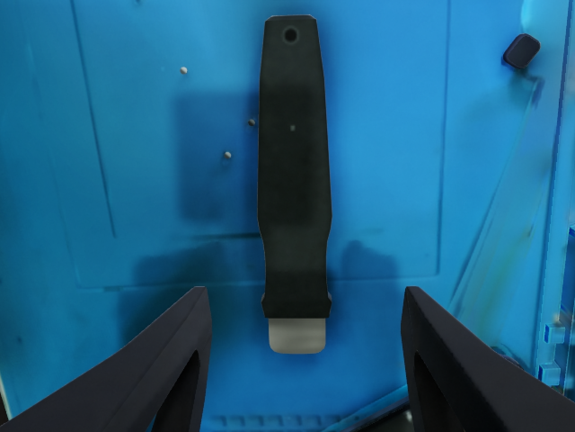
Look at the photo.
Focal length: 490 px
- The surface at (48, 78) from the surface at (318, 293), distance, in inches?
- 4.7 inches
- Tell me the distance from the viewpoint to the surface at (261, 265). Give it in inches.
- 7.3 inches
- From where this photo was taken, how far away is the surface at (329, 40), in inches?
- 6.3 inches
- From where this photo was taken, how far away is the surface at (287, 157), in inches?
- 6.3 inches
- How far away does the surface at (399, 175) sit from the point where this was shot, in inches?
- 6.8 inches
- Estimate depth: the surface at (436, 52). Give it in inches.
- 6.3 inches
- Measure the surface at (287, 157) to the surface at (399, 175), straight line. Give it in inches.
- 1.6 inches
